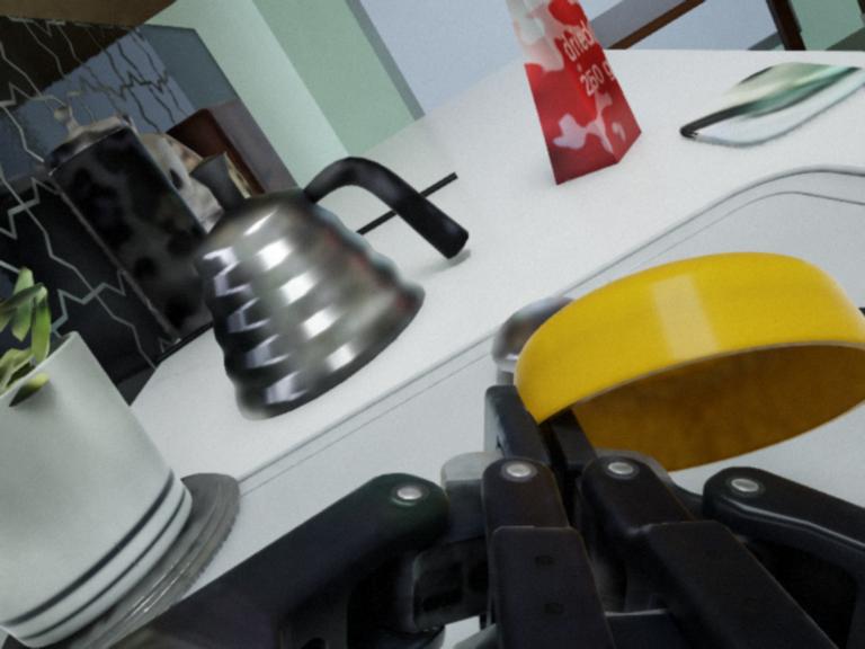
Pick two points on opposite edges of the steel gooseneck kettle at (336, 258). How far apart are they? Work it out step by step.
Real span: about 18.3 cm
Edge pixels: (204, 298), (458, 223)
Span in the image = sqrt((458 - 204)^2 + (298 - 223)^2) = 265 px
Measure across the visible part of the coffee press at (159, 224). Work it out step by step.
Real span: about 9.8 cm
Edge pixels: (115, 257), (187, 204)
Span in the image = sqrt((187 - 115)^2 + (257 - 204)^2) = 89 px
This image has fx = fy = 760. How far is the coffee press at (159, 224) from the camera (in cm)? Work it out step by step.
Distance = focal length * real span / span in the image = 760 * 9.8 / 89 = 83.7 cm
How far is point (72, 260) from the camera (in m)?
0.79
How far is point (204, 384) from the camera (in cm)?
66.1
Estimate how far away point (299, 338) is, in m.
0.47
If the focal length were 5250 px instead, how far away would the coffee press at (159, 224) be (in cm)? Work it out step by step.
Distance = focal length * real span / span in the image = 5250 * 9.8 / 89 = 578.1 cm
